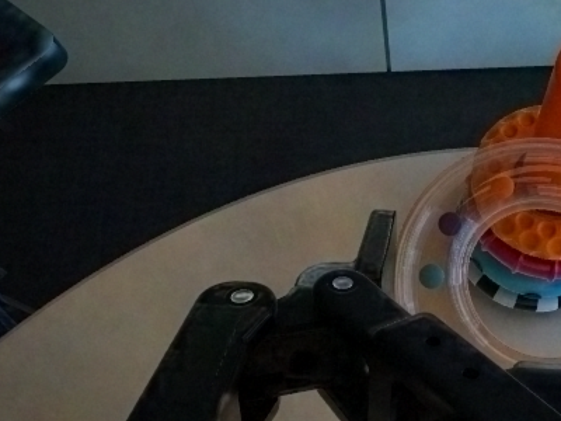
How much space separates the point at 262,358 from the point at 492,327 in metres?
0.272

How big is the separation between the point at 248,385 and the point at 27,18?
0.455 meters

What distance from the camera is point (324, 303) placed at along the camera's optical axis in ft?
0.370

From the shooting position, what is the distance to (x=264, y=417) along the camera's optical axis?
11.8cm

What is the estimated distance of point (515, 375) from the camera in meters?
0.090

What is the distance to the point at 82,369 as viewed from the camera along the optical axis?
1.308 ft

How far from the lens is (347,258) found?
15.23 inches

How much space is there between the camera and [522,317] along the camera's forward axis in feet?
1.128

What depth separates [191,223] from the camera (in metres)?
0.422

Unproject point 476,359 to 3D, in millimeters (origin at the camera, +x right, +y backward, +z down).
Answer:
(30, -84, 23)

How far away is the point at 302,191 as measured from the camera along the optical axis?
41.3 centimetres

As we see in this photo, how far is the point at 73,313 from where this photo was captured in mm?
415

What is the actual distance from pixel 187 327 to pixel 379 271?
40 millimetres

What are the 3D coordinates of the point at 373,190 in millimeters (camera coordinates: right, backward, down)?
(67, -402, -14)

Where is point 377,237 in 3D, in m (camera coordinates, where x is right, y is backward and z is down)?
(0.024, -0.138, 0.007)
